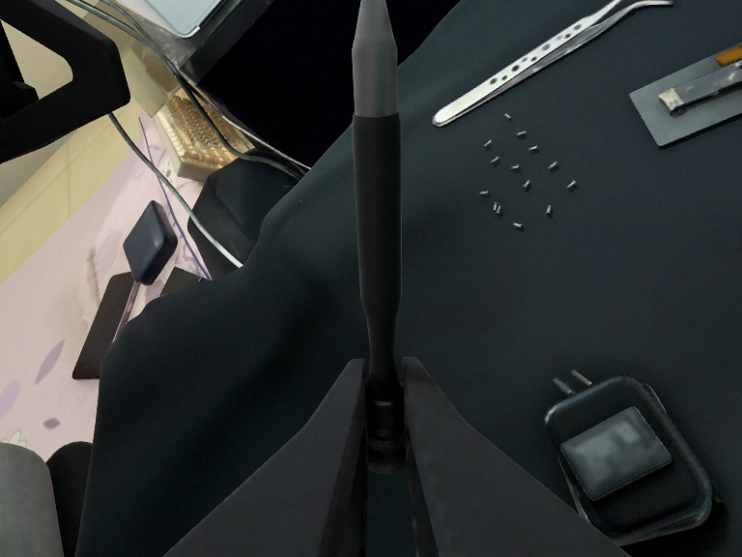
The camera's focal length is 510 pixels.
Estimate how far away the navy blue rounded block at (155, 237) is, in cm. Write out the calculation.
True size ≈ 9.4 cm
Endpoints: (132, 273), (168, 218)
Apparent size = √((168 - 132)² + (273 - 218)²) = 66 px
Distance = focal length × true size / apparent size = 510 × 9.4 / 66 = 72.6 cm
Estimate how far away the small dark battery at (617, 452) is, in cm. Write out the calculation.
True size ≈ 2.5 cm
Endpoints: (575, 475), (653, 433)
Apparent size = √((653 - 575)² + (475 - 433)²) = 89 px
Distance = focal length × true size / apparent size = 510 × 2.5 / 89 = 14.3 cm
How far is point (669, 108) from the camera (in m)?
0.207
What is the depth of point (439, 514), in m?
0.060
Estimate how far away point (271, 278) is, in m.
0.311
